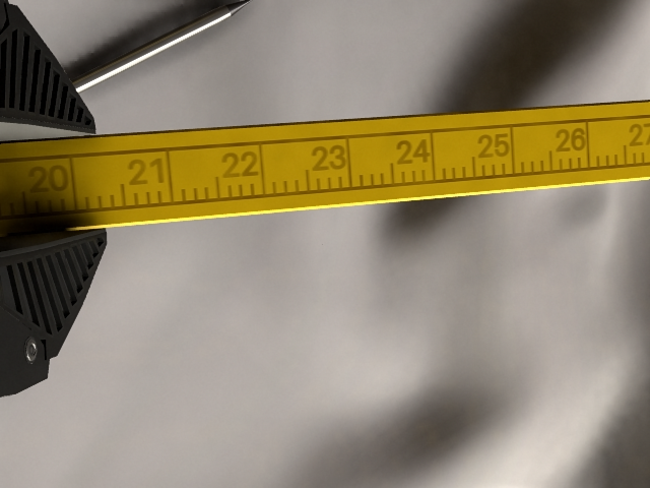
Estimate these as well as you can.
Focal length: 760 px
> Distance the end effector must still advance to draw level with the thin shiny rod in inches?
I'd say 6.7 inches.
